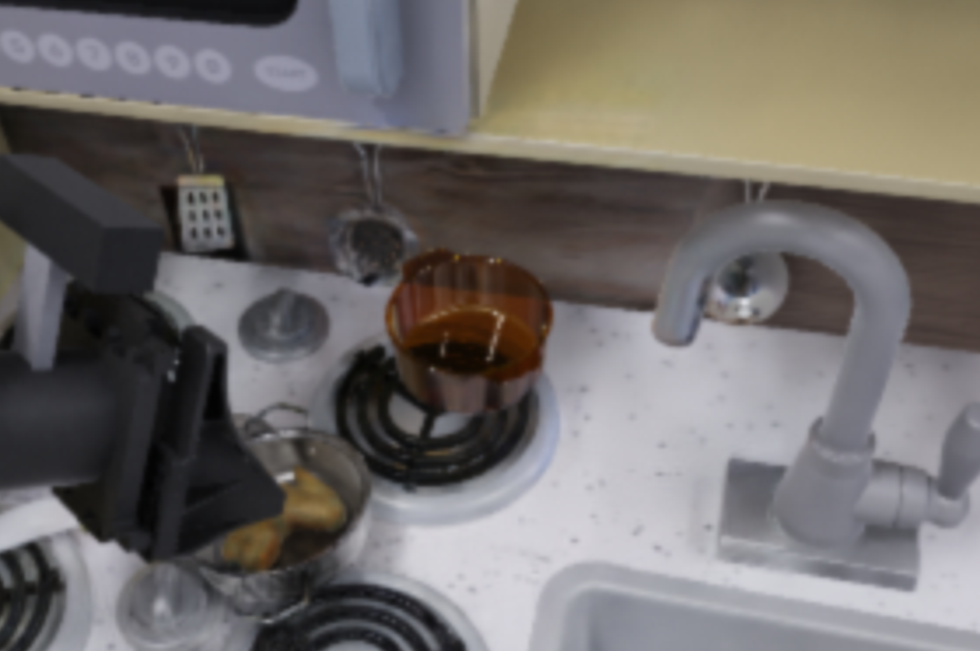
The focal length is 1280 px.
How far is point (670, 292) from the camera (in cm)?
53.9
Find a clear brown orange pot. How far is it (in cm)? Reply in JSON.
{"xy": [467, 306], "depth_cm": 71.8}
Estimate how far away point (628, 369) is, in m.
0.708
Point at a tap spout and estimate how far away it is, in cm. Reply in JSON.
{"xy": [701, 243], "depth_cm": 51.4}
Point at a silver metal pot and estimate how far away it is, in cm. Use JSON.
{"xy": [320, 561], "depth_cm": 59.6}
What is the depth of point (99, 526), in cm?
54.2
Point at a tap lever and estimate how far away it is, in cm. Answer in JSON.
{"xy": [967, 439], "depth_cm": 54.7}
